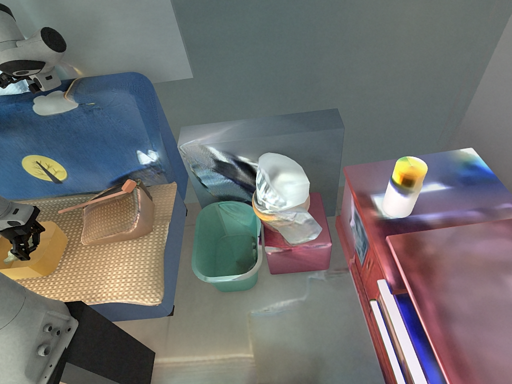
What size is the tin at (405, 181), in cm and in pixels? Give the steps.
True span ≈ 20.4 cm
Opposite edges: (392, 216), (416, 157)
Apparent span = √((416 − 392)² + (216 − 157)²) = 64 px
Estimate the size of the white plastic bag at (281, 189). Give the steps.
True span ≈ 20.9 cm
Opposite edges: (279, 210), (286, 156)
Apparent span = √((286 − 279)² + (210 − 156)²) = 54 px
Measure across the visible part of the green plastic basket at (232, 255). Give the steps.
True span ≈ 39.0 cm
Opposite edges: (227, 201), (227, 291)
Apparent span = 291 − 201 = 90 px
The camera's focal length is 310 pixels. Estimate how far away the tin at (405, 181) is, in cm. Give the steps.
Depth = focal length × true span / apparent span = 310 × 20.4 / 64 = 98.8 cm
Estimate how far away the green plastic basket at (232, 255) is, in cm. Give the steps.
Depth = focal length × true span / apparent span = 310 × 39.0 / 90 = 134.3 cm
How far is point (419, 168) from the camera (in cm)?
87.0
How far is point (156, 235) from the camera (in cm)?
109.4
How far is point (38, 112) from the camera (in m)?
1.05
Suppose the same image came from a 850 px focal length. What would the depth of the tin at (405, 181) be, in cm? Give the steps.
Depth = focal length × true span / apparent span = 850 × 20.4 / 64 = 270.9 cm
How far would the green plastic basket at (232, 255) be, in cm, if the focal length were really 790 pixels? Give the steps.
Depth = focal length × true span / apparent span = 790 × 39.0 / 90 = 342.3 cm
